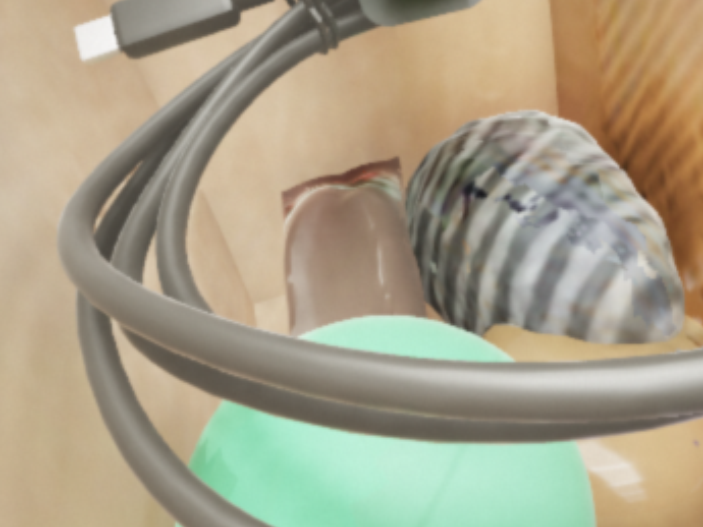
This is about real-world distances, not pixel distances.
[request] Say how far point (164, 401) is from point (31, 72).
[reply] around 65mm
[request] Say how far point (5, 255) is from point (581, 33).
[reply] around 162mm
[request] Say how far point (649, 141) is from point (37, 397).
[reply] around 152mm
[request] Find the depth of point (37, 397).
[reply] around 89mm
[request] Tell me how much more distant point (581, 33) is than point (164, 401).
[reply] around 60mm
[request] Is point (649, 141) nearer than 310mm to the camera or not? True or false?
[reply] true
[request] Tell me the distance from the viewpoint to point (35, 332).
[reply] around 95mm
